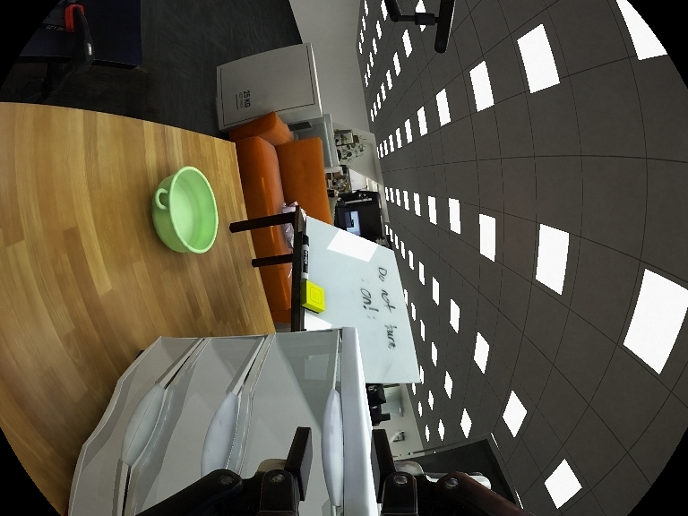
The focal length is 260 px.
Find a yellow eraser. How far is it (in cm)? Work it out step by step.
Pixel: (309, 302)
Edge pixels: (312, 311), (313, 284)
Size in pixels = sqrt((313 - 312)**2 + (311 - 284)**2) = 27 px
True size ~ 5.4 cm
Depth = focal length * true size / size in pixels = 260 * 5.4 / 27 = 52.0 cm
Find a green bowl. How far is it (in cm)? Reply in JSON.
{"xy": [196, 231], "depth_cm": 47.0}
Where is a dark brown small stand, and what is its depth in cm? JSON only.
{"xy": [300, 225], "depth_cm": 63.0}
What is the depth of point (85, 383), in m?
0.170
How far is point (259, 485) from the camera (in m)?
0.072
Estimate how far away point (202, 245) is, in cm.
44.4
